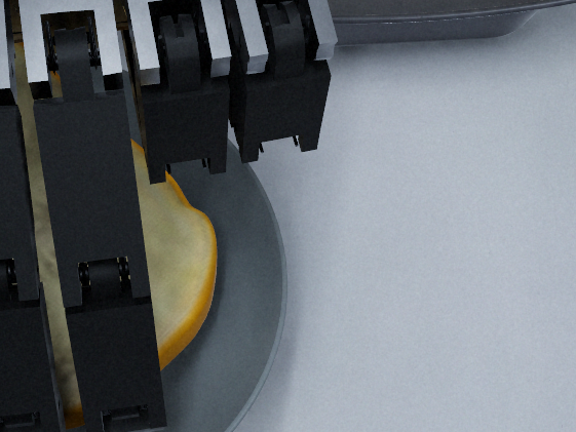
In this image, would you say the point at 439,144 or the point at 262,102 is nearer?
the point at 262,102

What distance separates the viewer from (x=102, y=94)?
0.348 meters

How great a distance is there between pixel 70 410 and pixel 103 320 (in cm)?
6.9

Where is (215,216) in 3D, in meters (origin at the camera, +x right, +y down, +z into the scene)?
(-0.029, 0.000, 0.498)

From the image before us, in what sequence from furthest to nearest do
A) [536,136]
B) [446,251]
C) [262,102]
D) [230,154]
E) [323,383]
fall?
1. [536,136]
2. [446,251]
3. [323,383]
4. [230,154]
5. [262,102]

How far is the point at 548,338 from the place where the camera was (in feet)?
1.941

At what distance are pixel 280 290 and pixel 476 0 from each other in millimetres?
217

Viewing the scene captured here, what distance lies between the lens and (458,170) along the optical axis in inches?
24.97

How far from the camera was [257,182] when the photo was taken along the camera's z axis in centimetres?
49.9

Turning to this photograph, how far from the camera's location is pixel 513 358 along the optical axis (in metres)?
0.584

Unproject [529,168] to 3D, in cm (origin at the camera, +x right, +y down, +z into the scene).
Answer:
(12.4, -2.4, 64.0)

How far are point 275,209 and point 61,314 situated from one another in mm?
194

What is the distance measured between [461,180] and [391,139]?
0.041m

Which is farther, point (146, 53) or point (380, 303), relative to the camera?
point (380, 303)

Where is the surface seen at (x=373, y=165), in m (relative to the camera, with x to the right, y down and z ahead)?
(0.043, -0.025, 0.630)

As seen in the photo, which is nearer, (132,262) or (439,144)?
(132,262)

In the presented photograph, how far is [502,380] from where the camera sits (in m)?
0.577

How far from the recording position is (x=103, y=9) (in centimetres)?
34.1

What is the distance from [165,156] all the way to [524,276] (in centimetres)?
27.1

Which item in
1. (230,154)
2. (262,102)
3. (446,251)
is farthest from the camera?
(446,251)

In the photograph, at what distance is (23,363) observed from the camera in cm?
36.5

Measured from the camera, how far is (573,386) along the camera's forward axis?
22.84 inches

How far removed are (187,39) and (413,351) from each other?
0.276m
